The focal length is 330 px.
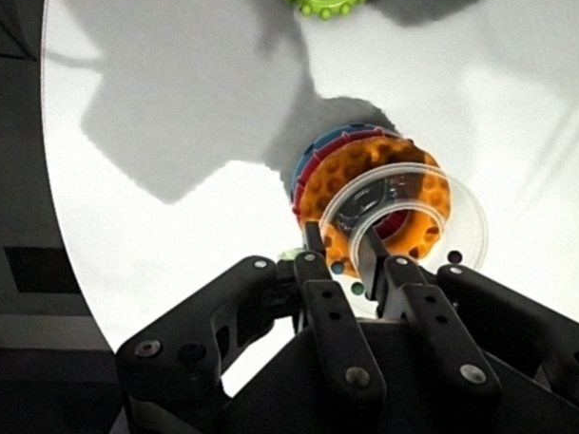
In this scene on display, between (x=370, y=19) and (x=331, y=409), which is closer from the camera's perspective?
(x=331, y=409)

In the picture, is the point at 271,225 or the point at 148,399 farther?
the point at 271,225

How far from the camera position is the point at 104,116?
236 mm

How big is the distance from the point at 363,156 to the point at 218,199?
132 mm

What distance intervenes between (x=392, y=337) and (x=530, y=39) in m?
0.241

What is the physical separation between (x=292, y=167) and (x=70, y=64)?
16.4cm

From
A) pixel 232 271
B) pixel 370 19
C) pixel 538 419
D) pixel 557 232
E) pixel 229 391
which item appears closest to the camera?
pixel 538 419

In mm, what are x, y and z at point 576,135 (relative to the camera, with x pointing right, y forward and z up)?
(216, 246, 61)

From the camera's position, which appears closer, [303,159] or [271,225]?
[303,159]

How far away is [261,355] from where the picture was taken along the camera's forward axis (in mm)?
327

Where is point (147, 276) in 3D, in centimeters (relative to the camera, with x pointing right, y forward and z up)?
(-12.4, 28.9, -5.2)

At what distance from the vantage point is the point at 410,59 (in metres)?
0.224

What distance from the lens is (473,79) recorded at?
23.0 centimetres

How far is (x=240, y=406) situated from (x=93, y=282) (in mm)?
276

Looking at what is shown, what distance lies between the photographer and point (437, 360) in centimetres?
7.3

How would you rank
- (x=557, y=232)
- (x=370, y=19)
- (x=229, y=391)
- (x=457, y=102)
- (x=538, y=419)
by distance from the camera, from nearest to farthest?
(x=538, y=419) < (x=370, y=19) < (x=457, y=102) < (x=557, y=232) < (x=229, y=391)

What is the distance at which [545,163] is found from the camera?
0.834 feet

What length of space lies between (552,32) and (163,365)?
29.5 cm

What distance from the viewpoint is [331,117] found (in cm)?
23.8

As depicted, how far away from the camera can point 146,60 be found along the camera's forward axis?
222 mm

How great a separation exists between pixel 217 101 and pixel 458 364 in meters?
0.216

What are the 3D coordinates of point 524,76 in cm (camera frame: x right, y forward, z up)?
(16.4, 22.9, 9.8)

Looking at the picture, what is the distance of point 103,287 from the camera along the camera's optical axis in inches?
11.52
